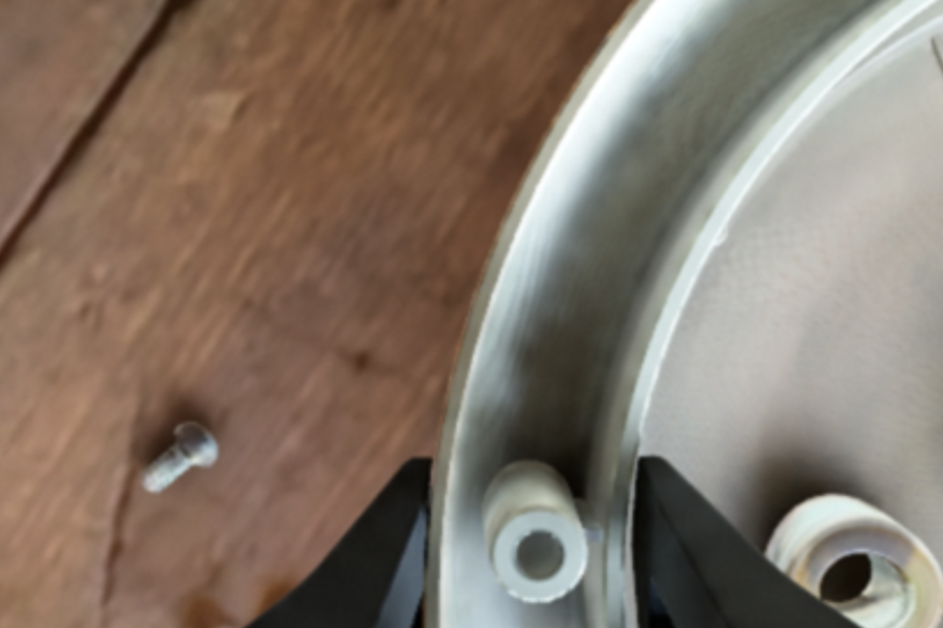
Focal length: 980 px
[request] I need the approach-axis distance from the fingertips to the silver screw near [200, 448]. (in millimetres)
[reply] 41 millimetres.
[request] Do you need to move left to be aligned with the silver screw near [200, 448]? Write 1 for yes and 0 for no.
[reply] 1
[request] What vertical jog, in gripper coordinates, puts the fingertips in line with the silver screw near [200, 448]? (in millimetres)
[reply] 26 millimetres down.
